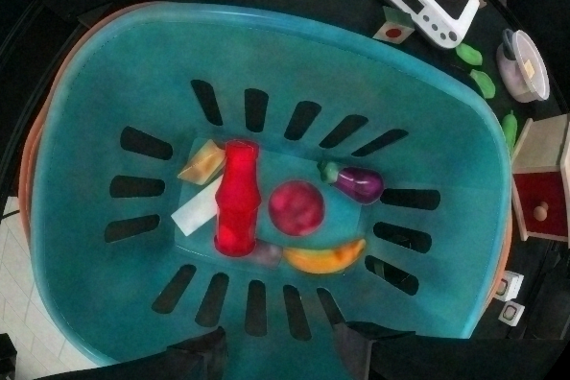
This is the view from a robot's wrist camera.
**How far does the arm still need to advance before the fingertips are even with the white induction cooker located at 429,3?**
about 12.7 centimeters

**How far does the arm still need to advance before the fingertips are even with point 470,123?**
about 2.8 centimeters

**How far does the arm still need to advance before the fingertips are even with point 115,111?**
about 4.7 centimeters

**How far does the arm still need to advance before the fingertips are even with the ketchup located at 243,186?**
about 6.8 centimeters

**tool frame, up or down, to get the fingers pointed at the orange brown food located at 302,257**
down

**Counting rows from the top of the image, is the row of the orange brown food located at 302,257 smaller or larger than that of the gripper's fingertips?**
smaller

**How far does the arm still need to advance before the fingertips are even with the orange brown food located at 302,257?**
about 11.7 centimeters

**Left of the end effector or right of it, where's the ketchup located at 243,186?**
left

